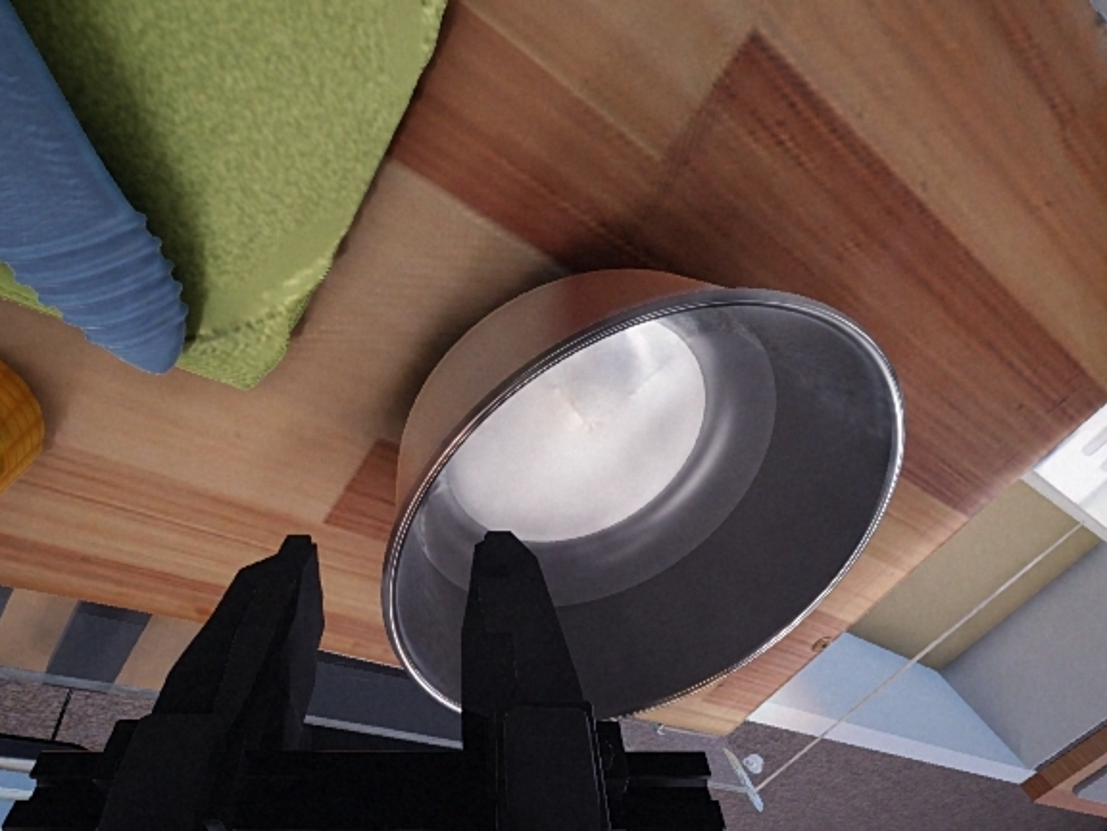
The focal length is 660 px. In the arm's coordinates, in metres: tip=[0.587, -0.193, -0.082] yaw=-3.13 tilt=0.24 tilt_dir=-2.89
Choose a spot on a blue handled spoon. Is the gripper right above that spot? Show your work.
Blue handled spoon: pixel (66, 251)
Spot straight below the gripper: (393, 554)
Offset right in the picture ≈ -0.044 m
Offset up in the picture ≈ 0.064 m
Picture right, in the arm's axes = (cos(yaw), sin(yaw)) = (cos(-3.13), sin(-3.13)) = (-1.000, -0.012)
Picture up, in the arm's axes = (-sin(yaw), cos(yaw)) = (0.012, -1.000)
Move = offset right · picture right + offset up · picture up = -0.044 · (-1.000, -0.012) + 0.064 · (0.012, -1.000) = (0.045, -0.063) m
New position = tip + move = (0.587, -0.193) + (0.045, -0.063) = (0.632, -0.256) m
Distance to move = √(0.045² + (-0.063)²) = 0.077 m
Lined up (within 0.02 m)? 0.077 ≥ 0.02, so no
